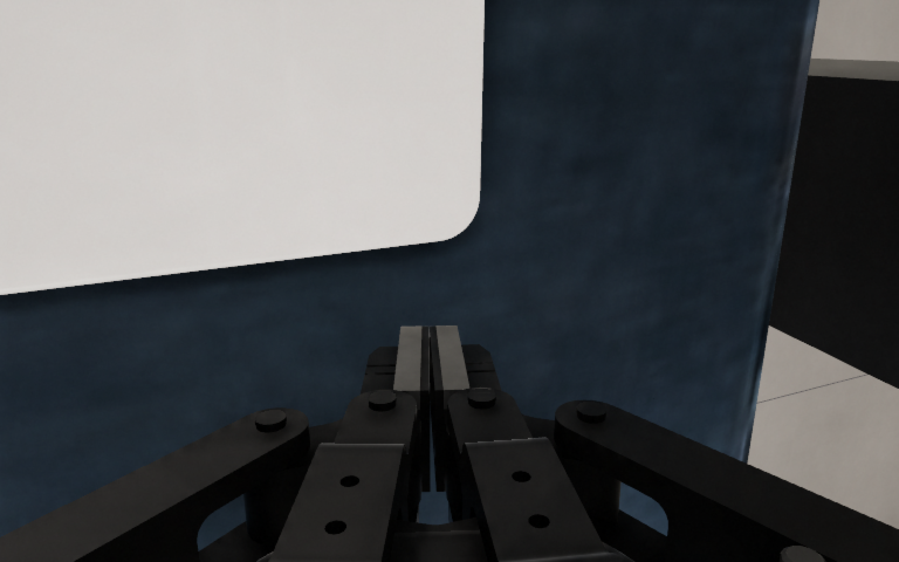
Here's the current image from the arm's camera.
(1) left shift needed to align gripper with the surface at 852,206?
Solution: No.
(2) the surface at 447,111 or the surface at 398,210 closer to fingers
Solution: surface at 398,210
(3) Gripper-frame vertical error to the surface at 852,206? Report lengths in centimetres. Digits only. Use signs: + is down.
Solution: -0.8
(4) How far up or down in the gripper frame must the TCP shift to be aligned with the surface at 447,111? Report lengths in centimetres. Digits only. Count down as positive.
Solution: -5.9
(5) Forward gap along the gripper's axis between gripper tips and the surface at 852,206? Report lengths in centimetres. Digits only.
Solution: 16.7
